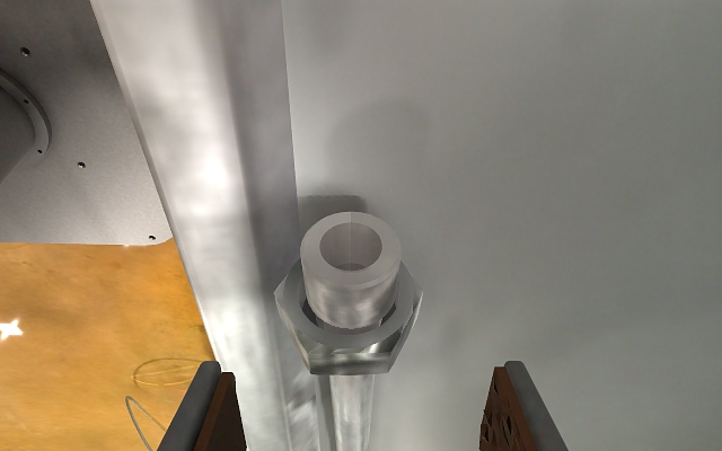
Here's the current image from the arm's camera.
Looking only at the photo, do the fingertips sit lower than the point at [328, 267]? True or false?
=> True.
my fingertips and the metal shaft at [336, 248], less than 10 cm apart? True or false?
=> True.
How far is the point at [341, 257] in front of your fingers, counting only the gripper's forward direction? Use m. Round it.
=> Approx. 0.05 m.
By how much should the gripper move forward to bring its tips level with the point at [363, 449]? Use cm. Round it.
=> Approx. 9 cm.
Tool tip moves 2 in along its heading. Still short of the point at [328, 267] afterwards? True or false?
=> False.
